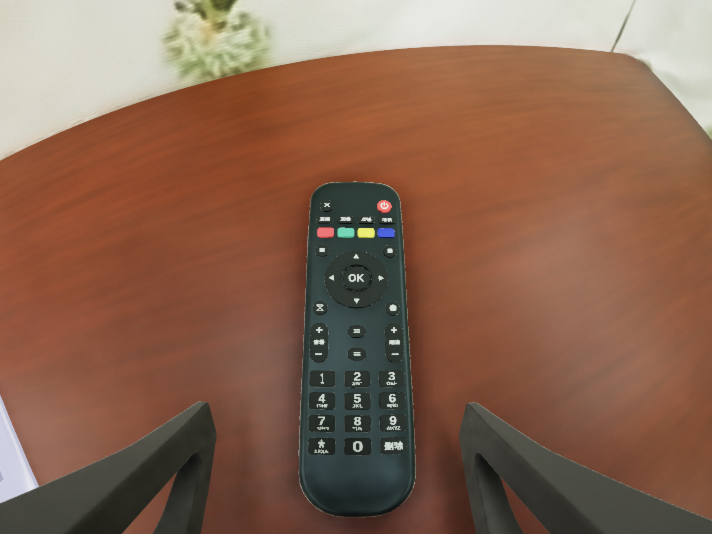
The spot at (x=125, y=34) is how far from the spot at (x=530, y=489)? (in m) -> 0.285 m
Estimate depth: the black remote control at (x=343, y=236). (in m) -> 0.168 m
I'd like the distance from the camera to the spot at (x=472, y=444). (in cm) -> 9.5 cm
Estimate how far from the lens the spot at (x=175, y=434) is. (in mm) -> 77 mm
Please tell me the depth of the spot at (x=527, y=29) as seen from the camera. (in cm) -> 27.7 cm
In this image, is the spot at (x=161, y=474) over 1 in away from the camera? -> yes
